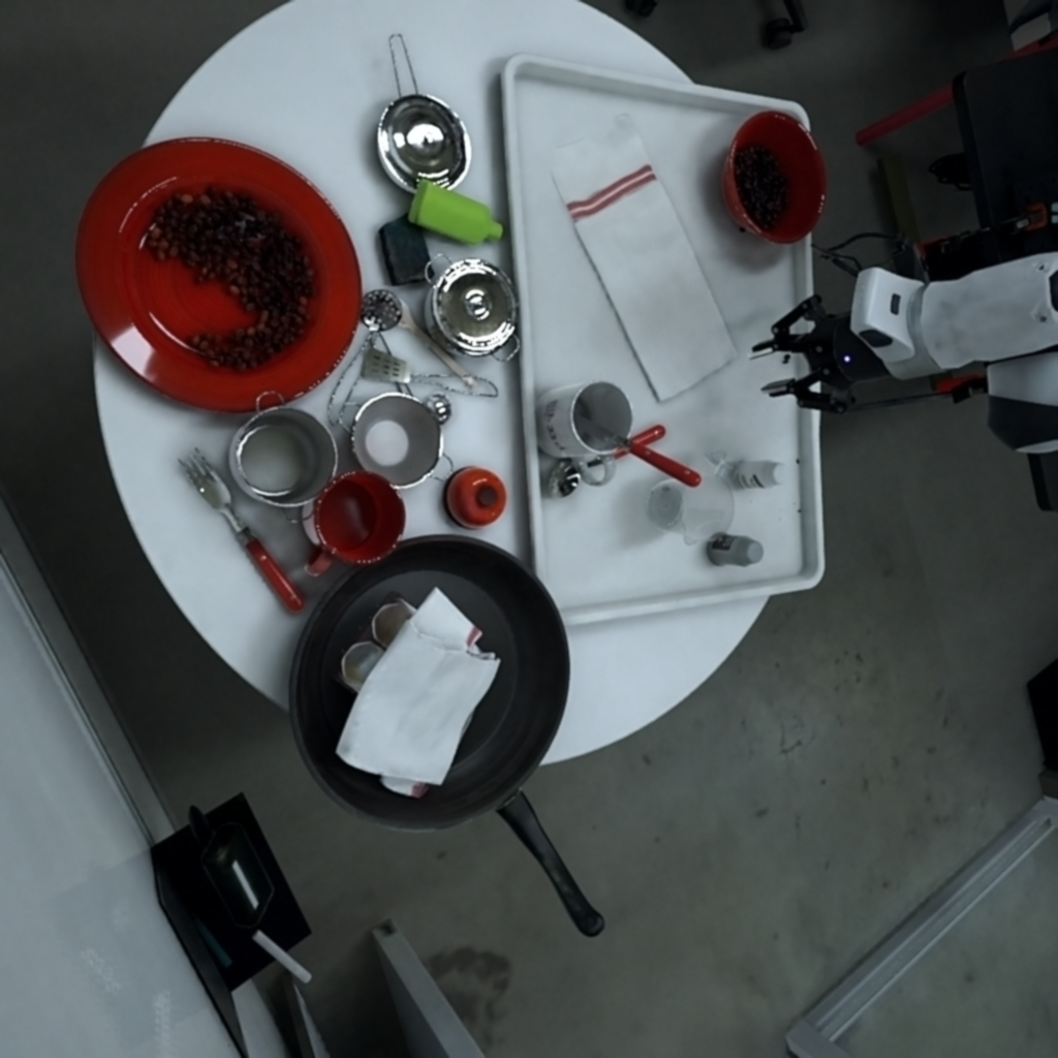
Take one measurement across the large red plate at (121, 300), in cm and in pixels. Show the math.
Real size ≈ 25.8 cm
Edge pixels: (125, 367), (310, 181)
Size in pixels = √((310 − 125)² + (367 − 181)²) = 262 px
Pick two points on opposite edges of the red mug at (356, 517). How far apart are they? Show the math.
Real size ≈ 10.6 cm
Edge pixels: (304, 529), (404, 507)
Size in pixels = √((404 − 304)² + (529 − 507)²) = 102 px
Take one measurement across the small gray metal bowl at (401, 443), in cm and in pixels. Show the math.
Real size ≈ 9.9 cm
Edge pixels: (379, 394), (410, 486)
Size in pixels = √((410 − 379)² + (486 − 394)²) = 97 px
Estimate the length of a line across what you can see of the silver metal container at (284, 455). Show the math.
Real size ≈ 9.6 cm
Edge pixels: (258, 500), (310, 413)
Size in pixels = √((310 − 258)² + (500 − 413)²) = 101 px
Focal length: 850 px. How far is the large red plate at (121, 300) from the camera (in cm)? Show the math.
Depth = focal length × real size ÷ size in pixels = 850 × 25.8 ÷ 262 = 83.7 cm
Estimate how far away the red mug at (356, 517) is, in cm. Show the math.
Depth = focal length × real size ÷ size in pixels = 850 × 10.6 ÷ 102 = 88.3 cm
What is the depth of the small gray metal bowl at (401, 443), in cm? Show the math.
Depth = focal length × real size ÷ size in pixels = 850 × 9.9 ÷ 97 = 86.8 cm
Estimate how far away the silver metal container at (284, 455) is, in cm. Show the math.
Depth = focal length × real size ÷ size in pixels = 850 × 9.6 ÷ 101 = 80.8 cm
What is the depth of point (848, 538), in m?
2.24
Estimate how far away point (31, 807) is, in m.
0.53
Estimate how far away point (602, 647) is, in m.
1.05
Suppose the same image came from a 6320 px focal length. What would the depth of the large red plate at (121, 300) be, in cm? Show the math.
Depth = focal length × real size ÷ size in pixels = 6320 × 25.8 ÷ 262 = 622.4 cm
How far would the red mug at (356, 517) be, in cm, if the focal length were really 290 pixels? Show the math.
Depth = focal length × real size ÷ size in pixels = 290 × 10.6 ÷ 102 = 30.1 cm
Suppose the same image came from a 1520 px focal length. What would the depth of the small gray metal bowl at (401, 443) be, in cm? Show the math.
Depth = focal length × real size ÷ size in pixels = 1520 × 9.9 ÷ 97 = 155.1 cm
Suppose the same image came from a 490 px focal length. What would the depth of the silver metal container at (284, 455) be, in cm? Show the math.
Depth = focal length × real size ÷ size in pixels = 490 × 9.6 ÷ 101 = 46.6 cm
